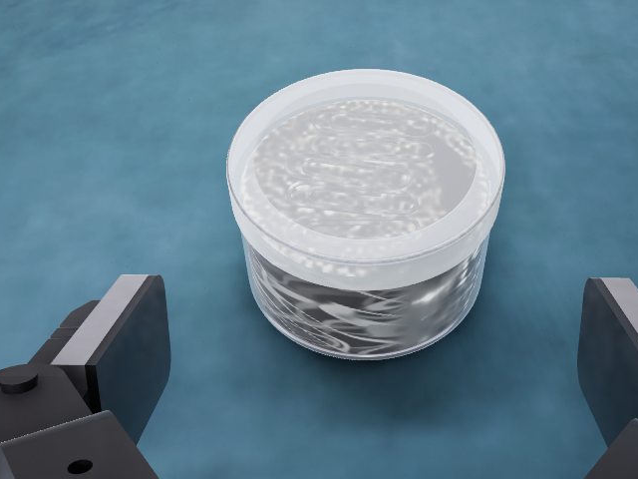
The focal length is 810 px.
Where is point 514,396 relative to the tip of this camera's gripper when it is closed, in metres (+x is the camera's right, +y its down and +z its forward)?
(0.033, 0.020, 0.023)

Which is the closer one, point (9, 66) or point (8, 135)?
point (8, 135)

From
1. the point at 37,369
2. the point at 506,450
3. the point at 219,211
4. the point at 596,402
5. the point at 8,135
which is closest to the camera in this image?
the point at 37,369

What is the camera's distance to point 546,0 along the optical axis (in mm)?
274

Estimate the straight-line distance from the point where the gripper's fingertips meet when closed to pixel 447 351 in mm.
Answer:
38

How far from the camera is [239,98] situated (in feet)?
0.810

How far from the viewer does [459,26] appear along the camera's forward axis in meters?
0.266

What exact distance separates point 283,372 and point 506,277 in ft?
0.196

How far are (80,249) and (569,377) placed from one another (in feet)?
0.408

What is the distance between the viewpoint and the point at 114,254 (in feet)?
0.683

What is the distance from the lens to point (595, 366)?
0.454ft

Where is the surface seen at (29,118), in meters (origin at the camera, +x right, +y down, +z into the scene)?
(-0.086, -0.036, 0.245)

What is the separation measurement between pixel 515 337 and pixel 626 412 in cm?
6.6

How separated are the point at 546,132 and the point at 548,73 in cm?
2.7

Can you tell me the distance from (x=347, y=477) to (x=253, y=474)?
0.064ft

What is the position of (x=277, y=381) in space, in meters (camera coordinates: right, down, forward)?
(-0.009, 0.032, 0.182)

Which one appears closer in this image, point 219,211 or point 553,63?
point 219,211

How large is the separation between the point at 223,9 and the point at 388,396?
0.518 feet

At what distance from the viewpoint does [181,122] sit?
0.241 metres

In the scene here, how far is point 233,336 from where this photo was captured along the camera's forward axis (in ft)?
0.625

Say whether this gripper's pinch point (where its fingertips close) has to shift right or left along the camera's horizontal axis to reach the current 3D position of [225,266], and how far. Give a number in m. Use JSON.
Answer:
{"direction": "left", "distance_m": 0.033}

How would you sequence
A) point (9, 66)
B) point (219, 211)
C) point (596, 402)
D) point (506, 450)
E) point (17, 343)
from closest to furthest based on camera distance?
1. point (596, 402)
2. point (506, 450)
3. point (17, 343)
4. point (219, 211)
5. point (9, 66)

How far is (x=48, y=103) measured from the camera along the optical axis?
0.816 feet

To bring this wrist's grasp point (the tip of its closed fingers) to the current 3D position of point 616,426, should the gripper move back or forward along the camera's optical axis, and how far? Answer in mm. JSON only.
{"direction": "back", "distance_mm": 28}

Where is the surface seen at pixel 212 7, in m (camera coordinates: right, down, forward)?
(-0.036, -0.079, 0.279)

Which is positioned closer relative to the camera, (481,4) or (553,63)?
(553,63)

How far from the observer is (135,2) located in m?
0.282
